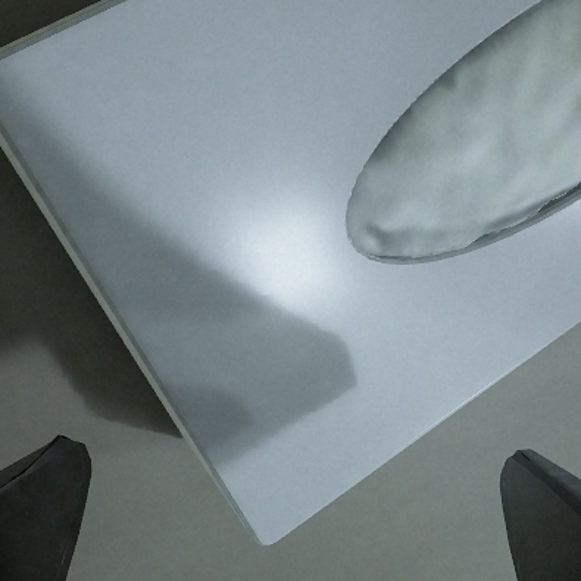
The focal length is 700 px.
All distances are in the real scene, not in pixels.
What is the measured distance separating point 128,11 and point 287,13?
1.22 inches

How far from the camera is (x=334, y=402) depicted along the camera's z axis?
6.67 inches

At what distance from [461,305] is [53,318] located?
0.112 metres

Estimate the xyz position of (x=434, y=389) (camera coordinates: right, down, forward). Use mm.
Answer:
(38, 26, 182)

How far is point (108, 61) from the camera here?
12.7cm

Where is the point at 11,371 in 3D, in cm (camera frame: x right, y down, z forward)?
(-7.8, 2.3, 19.5)

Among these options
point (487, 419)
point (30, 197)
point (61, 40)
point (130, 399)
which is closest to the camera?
point (61, 40)

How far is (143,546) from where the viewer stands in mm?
229

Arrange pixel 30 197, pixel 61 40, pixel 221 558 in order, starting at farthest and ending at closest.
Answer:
pixel 221 558
pixel 30 197
pixel 61 40

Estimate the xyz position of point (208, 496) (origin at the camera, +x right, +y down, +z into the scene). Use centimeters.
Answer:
(-2.8, 7.0, 23.5)

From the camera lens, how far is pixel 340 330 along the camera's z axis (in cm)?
16.4

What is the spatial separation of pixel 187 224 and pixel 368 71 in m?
0.050

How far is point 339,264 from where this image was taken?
0.159 metres

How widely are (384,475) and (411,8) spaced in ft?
0.579

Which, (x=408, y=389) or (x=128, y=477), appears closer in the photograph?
(x=408, y=389)

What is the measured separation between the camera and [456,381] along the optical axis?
0.185 metres

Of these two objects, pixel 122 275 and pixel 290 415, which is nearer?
pixel 122 275

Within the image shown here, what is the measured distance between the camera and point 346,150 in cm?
15.2

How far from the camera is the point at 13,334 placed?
0.193 metres

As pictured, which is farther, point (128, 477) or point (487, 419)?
point (487, 419)

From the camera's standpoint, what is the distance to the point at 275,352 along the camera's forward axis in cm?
15.8

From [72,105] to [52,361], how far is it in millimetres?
95

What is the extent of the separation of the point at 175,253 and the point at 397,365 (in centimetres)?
6.6
